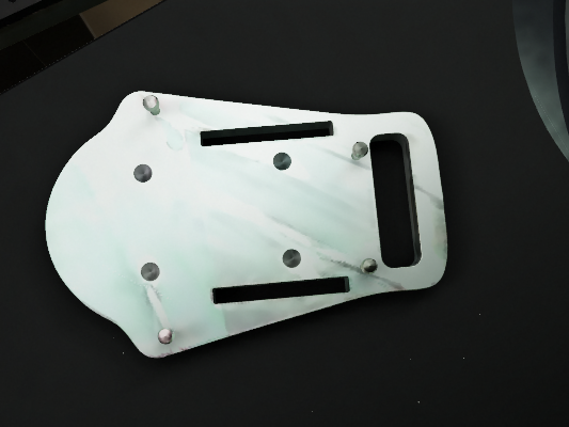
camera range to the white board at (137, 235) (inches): 20.0
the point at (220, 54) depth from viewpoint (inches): 21.6
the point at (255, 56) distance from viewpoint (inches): 21.7
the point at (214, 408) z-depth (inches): 20.4
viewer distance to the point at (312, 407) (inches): 20.5
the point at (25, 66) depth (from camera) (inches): 46.1
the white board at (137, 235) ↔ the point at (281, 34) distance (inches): 7.4
